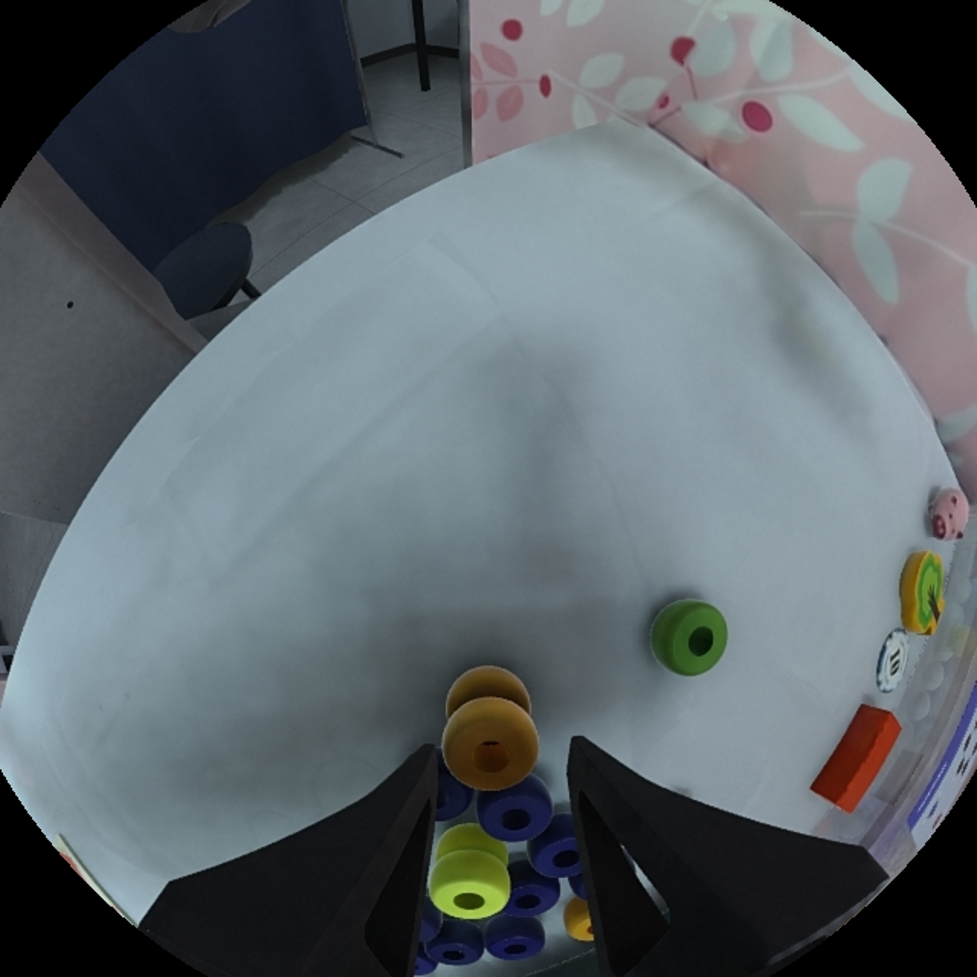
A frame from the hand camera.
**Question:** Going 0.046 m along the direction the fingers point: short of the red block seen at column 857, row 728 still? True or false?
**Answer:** false

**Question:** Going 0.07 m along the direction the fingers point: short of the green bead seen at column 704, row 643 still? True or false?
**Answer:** false

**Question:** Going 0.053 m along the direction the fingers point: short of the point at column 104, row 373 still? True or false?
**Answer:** true

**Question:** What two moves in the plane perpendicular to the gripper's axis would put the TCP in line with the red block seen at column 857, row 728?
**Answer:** 0.195 m right / 0.061 m down

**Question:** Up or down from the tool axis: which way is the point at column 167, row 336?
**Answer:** up

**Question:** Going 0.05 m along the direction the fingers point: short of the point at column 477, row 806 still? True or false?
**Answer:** false

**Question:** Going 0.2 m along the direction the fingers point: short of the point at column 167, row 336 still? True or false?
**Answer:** false

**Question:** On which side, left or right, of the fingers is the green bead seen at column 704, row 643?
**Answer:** right

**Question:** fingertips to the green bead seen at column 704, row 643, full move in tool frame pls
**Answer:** 0.075 m right / 0.011 m up / 0.036 m forward

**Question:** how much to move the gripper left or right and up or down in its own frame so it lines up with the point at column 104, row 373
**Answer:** 0.242 m left / 0.137 m up

